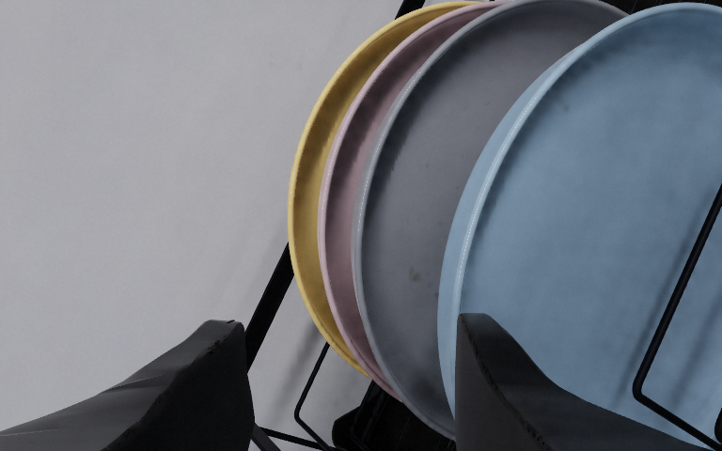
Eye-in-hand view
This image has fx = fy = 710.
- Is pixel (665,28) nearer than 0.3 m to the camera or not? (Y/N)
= Y
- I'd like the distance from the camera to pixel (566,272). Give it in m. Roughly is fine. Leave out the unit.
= 0.24
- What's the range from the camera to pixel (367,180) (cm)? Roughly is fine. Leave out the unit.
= 24
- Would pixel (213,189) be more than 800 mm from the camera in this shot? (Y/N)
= N
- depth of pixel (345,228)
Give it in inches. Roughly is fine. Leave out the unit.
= 11
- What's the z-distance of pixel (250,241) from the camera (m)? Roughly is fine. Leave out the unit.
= 0.49
